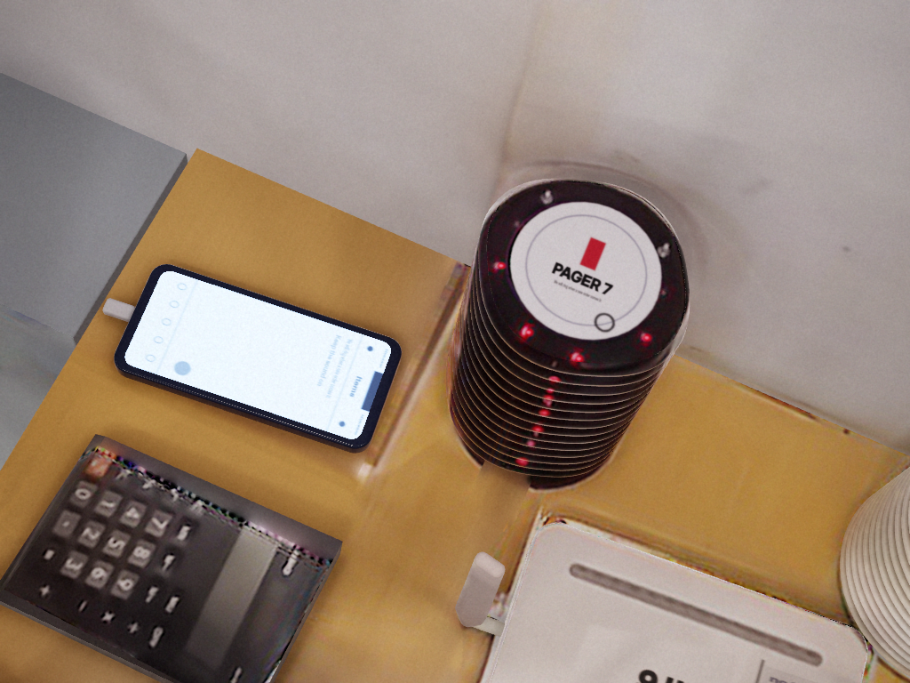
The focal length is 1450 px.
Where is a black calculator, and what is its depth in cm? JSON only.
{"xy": [146, 562], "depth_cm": 76.3}
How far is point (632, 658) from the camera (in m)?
0.766
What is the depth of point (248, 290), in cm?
84.8
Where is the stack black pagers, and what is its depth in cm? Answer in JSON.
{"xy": [625, 262], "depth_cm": 68.2}
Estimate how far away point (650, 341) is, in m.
0.667
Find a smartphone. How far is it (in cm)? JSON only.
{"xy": [271, 343], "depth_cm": 83.6}
